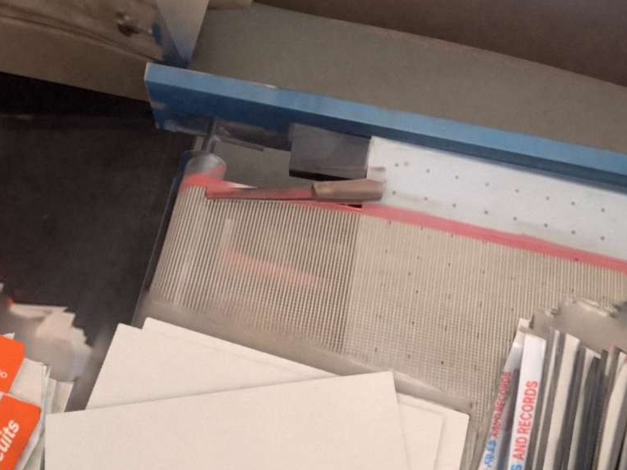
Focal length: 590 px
quick q: the flat sheet at column 127, row 375 farther from cam than the spot at column 431, row 139?
=> No.
quick q: the spot at column 191, row 137 farther from cam than the spot at column 13, row 392?
=> Yes.
quick q: the spot at column 447, row 148 farther from cam than the spot at column 481, row 467?
=> Yes.
